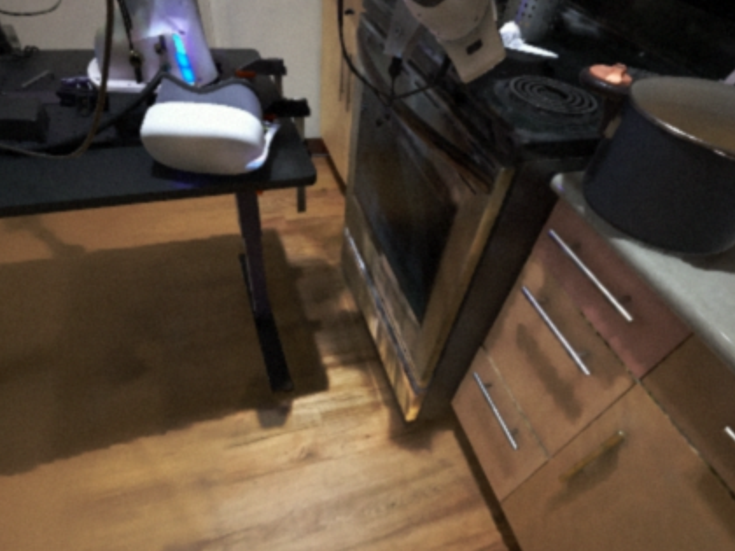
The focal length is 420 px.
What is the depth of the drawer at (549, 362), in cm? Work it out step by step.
Actual size ~ 29.4 cm
Edge pixels: (502, 307), (596, 418)
Apparent size = sqrt((596 - 502)**2 + (418 - 307)**2) = 145 px
Depth = focal length * actual size / apparent size = 420 * 29.4 / 145 = 85.2 cm
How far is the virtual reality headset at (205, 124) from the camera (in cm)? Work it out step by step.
Actual size ~ 21.3 cm
Edge pixels: (143, 118), (277, 131)
Apparent size = sqrt((277 - 143)**2 + (131 - 118)**2) = 135 px
Depth = focal length * actual size / apparent size = 420 * 21.3 / 135 = 66.3 cm
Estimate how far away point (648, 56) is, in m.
0.941
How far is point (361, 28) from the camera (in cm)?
107.1
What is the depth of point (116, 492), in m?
1.099
